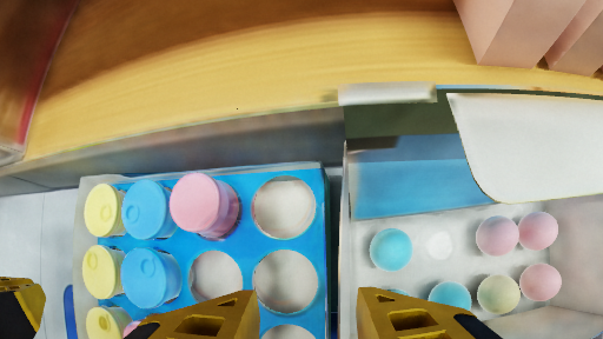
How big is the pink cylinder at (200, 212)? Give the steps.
Real span ≈ 4.0 cm
Edges: (194, 233), (213, 177)
Apparent span = sqrt((213 - 194)^2 + (233 - 177)^2) = 59 px
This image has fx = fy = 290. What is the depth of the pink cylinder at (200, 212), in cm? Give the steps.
Depth = focal length * real span / apparent span = 290 * 4.0 / 59 = 19.7 cm
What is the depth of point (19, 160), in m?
0.155
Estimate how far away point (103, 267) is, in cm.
19.6
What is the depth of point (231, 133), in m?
0.160
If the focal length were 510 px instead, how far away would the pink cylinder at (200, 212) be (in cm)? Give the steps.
Depth = focal length * real span / apparent span = 510 * 4.0 / 59 = 34.6 cm
